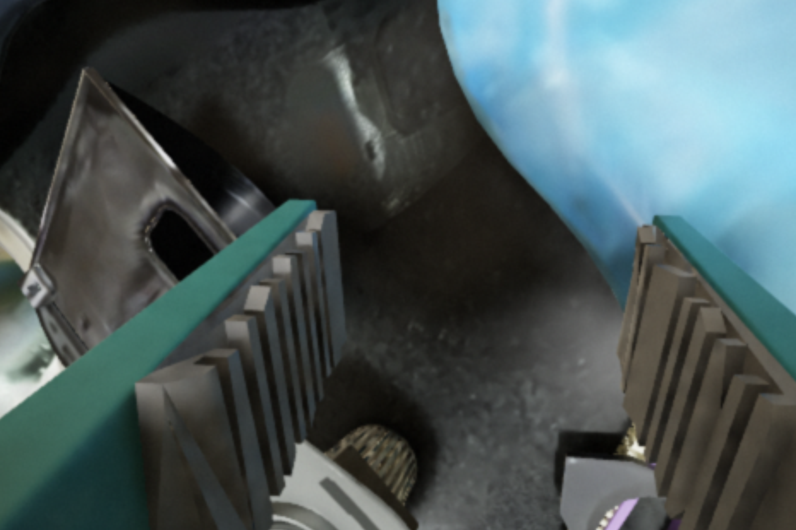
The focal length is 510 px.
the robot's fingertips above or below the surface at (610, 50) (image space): below
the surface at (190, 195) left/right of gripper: left
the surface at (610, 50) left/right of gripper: right
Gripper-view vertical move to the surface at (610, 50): up
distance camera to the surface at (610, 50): 13.8 centimeters
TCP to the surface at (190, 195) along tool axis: 10.0 centimeters
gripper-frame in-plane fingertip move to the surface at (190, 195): left 10.3 centimeters; down 1.8 centimeters
